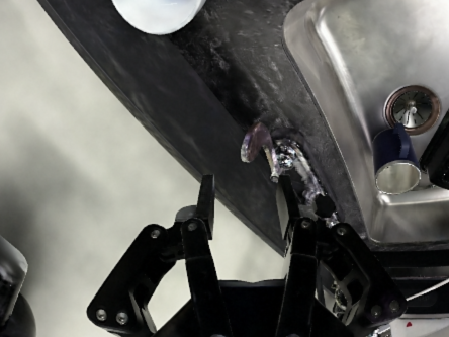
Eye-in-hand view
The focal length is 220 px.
Question: How far do the fingertips need to slide left or right to match up with the black plastic container at column 443, row 161?
Answer: right: 388 mm

Question: How big is the gap between the gripper tips and the tap lever handle at column 262, row 136?
Answer: around 68 mm

Question: Determine whether pixel column 88, row 109 is within 410 mm of the end-effector fingertips. Write 1 for yes and 0 for no.
Answer: 1

Question: Please estimate the fingertips' distance from the sink strainer.
Answer: around 373 mm

Question: Question for the scene: gripper goes 100 mm ahead in its facing direction — is pixel column 343, row 40 still beyond it? Write 1 for yes and 0 for no.
Answer: 1

Question: Is the gripper currently to the right of the dark blue mug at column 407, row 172, so that it must move left? Write 1 for yes and 0 for no.
Answer: 0

Question: If the hand keeps moving straight where it points, how far until the fingertips are level with the dark blue mug?
Answer: around 147 mm

